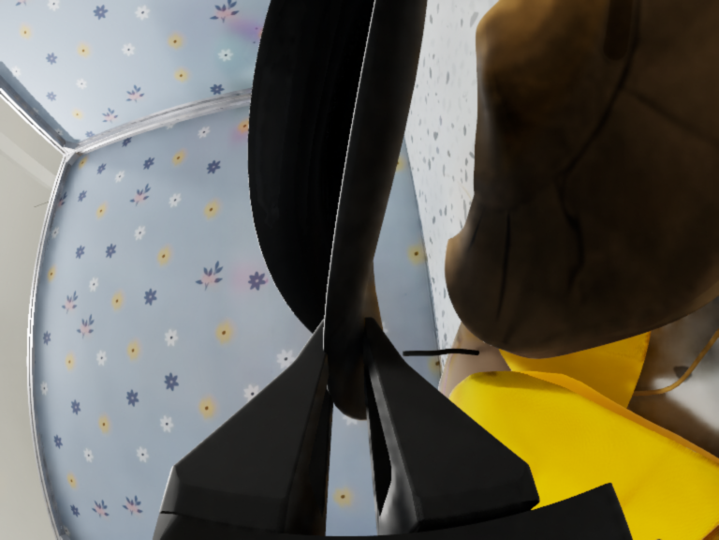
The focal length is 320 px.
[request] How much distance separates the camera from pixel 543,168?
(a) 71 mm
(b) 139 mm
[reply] (b) 139 mm
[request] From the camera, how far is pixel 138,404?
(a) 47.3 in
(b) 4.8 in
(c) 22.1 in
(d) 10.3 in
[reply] (c) 22.1 in
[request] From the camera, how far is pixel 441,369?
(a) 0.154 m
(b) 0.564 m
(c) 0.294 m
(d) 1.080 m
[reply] (b) 0.564 m
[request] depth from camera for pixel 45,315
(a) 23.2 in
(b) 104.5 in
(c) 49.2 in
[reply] (a) 23.2 in
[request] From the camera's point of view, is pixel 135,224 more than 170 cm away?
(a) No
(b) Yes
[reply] (a) No
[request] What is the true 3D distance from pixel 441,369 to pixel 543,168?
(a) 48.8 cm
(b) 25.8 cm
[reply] (a) 48.8 cm
